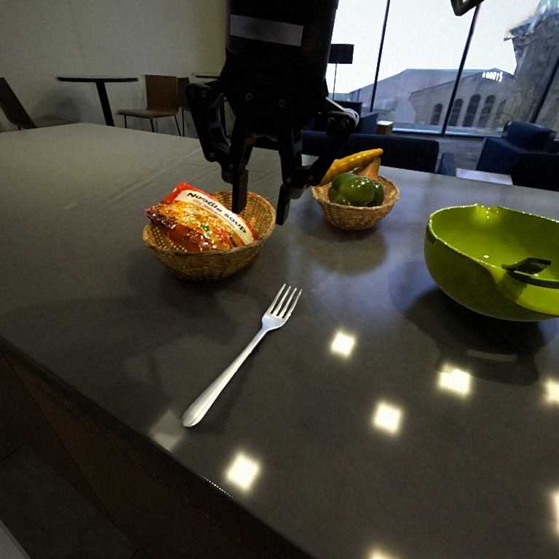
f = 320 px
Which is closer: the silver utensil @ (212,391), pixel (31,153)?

The silver utensil @ (212,391) is closer to the camera.

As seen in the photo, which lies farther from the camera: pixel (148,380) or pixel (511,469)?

The farther one is pixel (148,380).

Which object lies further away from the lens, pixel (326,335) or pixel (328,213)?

Farther: pixel (328,213)

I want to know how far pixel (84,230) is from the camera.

22.5 in from the camera.

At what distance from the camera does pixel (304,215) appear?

About 25.3 in.

